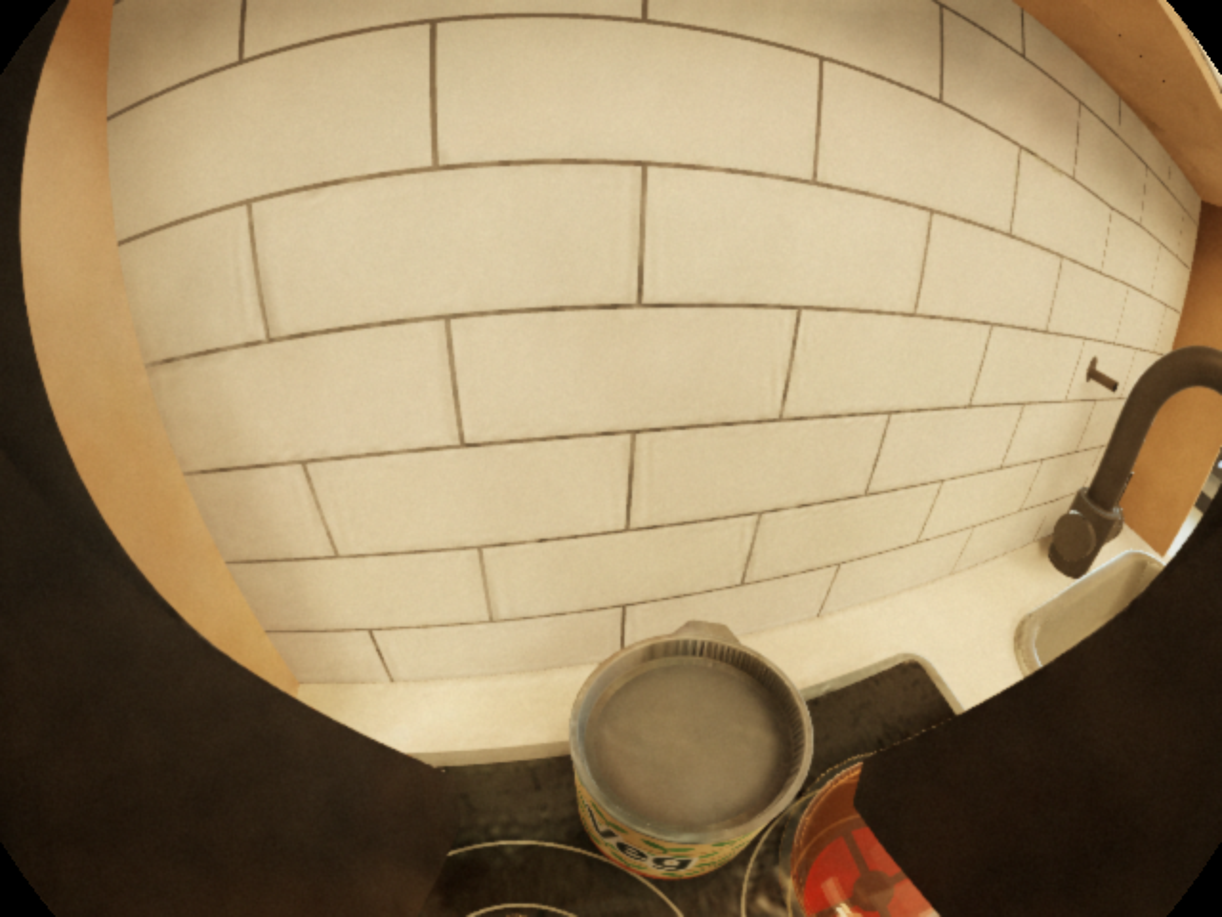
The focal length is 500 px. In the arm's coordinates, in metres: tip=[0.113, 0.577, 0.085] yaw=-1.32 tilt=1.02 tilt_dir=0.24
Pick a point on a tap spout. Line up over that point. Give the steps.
Tap spout: at (1148, 400)
Spot straight below the gripper: (636, 882)
Offset right in the image ≈ 0.296 m
Offset up in the image ≈ 0.124 m
Image right, in the arm's axes = (cos(yaw), sin(yaw)) = (cos(-1.32), sin(-1.32)) = (0.248, -0.969)
Image up, in the arm's axes = (-sin(yaw), cos(yaw)) = (0.969, 0.248)
Move = offset right × image right + offset up × image up = 0.296 × (0.248, -0.969) + 0.124 × (0.969, 0.248) = (0.194, -0.256) m
New position = tip + move = (0.113, 0.577) + (0.194, -0.256) = (0.307, 0.321) m
Distance to move = √(0.194² + (-0.256)²) = 0.321 m
Lined up before moving (within 0.02 m)? 0.321 ≥ 0.02, so no
